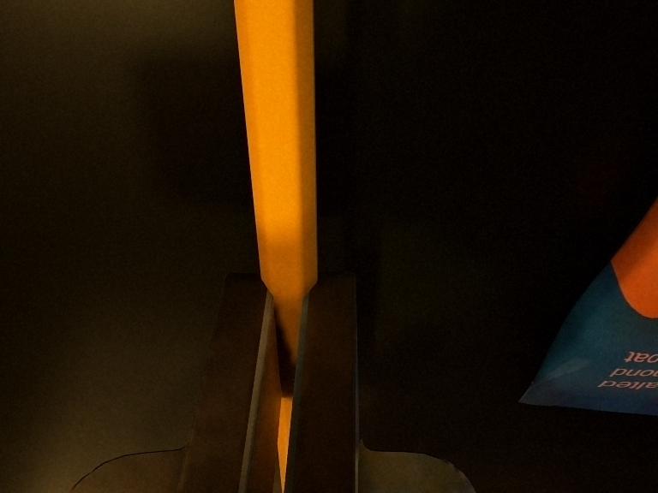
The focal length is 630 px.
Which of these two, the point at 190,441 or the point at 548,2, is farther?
the point at 548,2

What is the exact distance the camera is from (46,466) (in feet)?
0.61

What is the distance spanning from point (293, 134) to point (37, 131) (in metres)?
0.07

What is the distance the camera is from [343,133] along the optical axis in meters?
0.11

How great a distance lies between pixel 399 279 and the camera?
0.443 feet

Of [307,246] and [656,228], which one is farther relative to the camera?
[656,228]

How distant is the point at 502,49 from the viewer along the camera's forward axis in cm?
10.1

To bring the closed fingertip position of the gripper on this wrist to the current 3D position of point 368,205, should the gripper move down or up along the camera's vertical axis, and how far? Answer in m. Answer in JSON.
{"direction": "up", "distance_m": 0.019}

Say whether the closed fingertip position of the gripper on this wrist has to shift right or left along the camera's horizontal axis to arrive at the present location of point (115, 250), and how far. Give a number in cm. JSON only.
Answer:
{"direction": "left", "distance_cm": 3.9}

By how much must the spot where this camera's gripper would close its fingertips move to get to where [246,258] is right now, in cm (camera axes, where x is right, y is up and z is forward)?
(-1.2, 0.8, 3.8)

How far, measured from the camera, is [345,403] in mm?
68

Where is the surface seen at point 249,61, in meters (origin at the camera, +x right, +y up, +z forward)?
(-0.008, 0.018, 0.060)

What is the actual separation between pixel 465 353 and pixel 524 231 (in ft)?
0.13

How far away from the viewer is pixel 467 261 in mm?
131

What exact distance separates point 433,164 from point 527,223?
2.4 cm

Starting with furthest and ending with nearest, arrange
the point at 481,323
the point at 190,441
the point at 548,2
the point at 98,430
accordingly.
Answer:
the point at 98,430, the point at 481,323, the point at 548,2, the point at 190,441

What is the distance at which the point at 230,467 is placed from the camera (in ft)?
0.20

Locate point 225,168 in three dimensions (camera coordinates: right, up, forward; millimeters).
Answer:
(-19, 14, 116)

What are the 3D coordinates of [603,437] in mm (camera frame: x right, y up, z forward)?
(76, -53, 176)

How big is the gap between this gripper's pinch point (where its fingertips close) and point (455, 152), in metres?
0.04

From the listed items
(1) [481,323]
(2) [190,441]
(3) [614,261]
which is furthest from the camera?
(1) [481,323]

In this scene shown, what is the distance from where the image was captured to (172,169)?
0.382ft

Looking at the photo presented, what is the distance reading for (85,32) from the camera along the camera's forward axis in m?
0.10

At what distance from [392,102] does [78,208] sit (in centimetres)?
6.4

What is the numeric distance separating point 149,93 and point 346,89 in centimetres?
3.3

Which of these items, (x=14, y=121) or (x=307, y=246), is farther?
(x=14, y=121)
